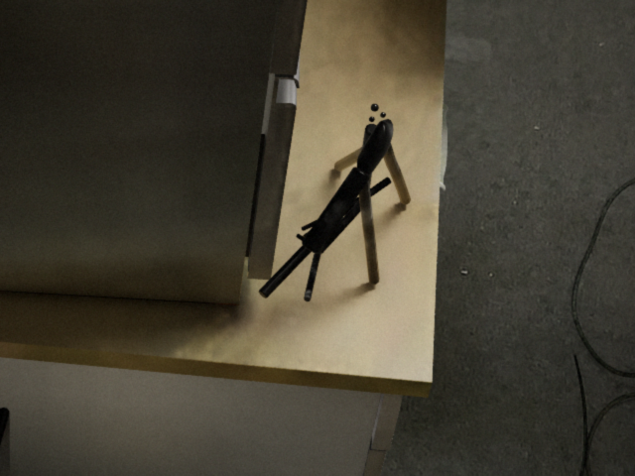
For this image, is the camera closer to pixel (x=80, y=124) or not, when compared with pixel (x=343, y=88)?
yes
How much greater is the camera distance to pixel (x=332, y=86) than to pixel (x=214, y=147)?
The gap is 0.35 m.
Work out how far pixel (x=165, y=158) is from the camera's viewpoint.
2.13 m from the camera.
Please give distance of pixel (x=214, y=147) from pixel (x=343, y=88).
About 0.37 m.
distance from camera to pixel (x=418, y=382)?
The camera is 2.30 m from pixel (x=418, y=382).
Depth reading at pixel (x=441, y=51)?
Pixel (x=441, y=51) sits about 2.49 m away.
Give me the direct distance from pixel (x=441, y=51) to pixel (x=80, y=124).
Just about 0.52 m.
